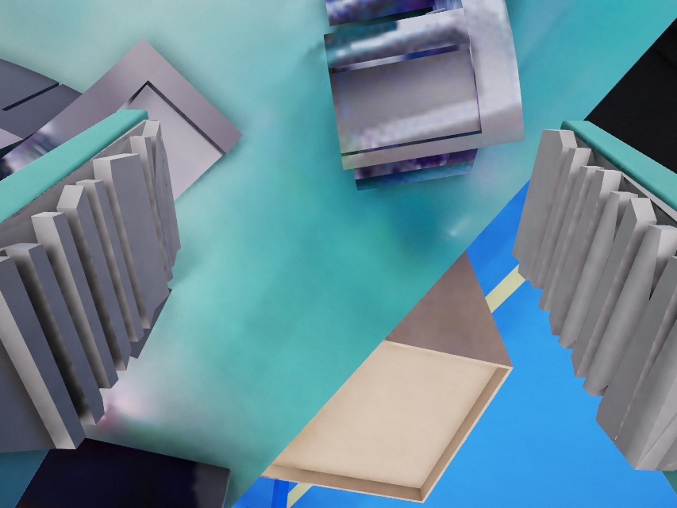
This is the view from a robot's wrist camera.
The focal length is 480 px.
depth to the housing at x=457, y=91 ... 10.5cm
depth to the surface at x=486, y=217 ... 18.2cm
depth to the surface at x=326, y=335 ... 21.5cm
